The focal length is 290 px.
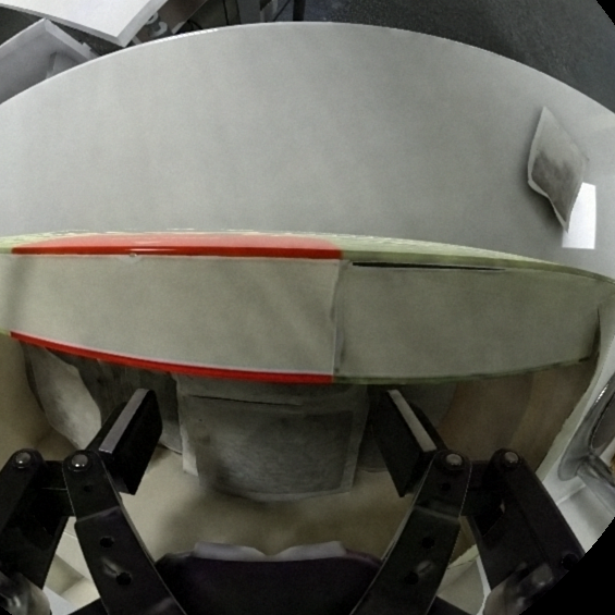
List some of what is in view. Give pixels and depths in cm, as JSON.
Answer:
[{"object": "tea bag", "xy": [552, 169], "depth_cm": 14.9}, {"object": "green tea box", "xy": [531, 366], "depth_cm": 5.0}]

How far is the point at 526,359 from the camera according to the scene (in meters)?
0.050

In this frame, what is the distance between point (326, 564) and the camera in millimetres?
44

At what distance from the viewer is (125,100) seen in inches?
4.93

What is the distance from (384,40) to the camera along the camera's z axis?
0.126 meters

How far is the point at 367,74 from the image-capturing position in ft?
0.439

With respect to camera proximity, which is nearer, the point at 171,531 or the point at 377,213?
the point at 171,531

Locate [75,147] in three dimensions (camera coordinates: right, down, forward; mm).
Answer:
(-152, -104, 130)

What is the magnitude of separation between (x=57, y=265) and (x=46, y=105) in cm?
21.1

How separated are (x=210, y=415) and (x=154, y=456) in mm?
75

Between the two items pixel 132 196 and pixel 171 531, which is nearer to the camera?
pixel 171 531

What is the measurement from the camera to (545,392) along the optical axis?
0.268 ft

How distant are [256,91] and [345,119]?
0.054 meters

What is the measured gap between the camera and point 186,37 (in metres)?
0.116

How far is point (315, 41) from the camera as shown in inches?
4.92

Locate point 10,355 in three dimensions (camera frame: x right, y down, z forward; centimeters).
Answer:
(-16.1, 3.4, 10.2)

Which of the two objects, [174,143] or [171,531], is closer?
[171,531]

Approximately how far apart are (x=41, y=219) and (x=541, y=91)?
1.313 ft
